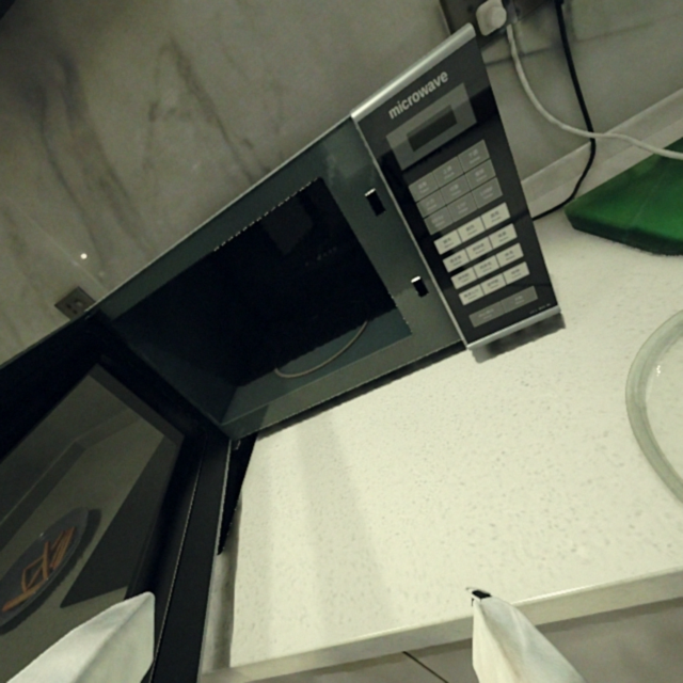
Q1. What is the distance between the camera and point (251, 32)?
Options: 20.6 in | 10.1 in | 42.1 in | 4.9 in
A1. 20.6 in

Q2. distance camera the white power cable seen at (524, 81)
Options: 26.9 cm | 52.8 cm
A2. 52.8 cm

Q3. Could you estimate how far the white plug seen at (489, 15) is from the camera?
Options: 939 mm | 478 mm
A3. 478 mm

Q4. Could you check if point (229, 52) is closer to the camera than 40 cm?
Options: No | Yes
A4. No

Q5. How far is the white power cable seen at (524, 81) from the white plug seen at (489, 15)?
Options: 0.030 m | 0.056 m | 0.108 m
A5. 0.108 m

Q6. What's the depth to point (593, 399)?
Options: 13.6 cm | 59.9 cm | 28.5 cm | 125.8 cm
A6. 28.5 cm

